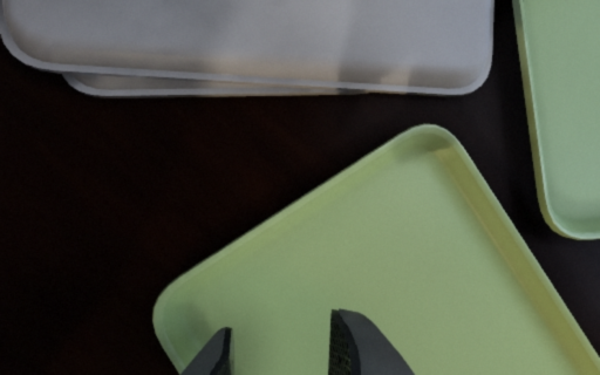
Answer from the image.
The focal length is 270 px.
<question>Right or left: which way to slide the gripper toward the white tray @ <136, 87>? Use a full sentence.</question>
<answer>To center on the white tray @ <136, 87>, the arm must translate left.</answer>
<question>Left or right: where is the point at <422, 222> relative to the jaws? Use a full sentence.</question>
<answer>The side of the gripper that the point at <422, 222> is on is the right.</answer>
<question>How far must the arm move sideways so the gripper is aligned with the point at <209, 63> in inches? No need to be exact. Use a full sentence.</question>
<answer>The TCP must translate sideways to align with the point at <209, 63>, by 2 inches to the left.</answer>
<question>If the end effector should aim straight at the point at <252, 162>, what in-plane move is needed in inches? No need to be exact. Use a full sentence.</question>
<answer>Relative to where the gripper currently aims, the point at <252, 162> lies 1 inch to the left and 2 inches up.</answer>
<question>End effector frame, image vertical: up or down toward the white tray @ <136, 87>? Use a full sentence.</question>
<answer>From the wrist cam's viewpoint, getting the tool on the white tray @ <136, 87> means going up.</answer>
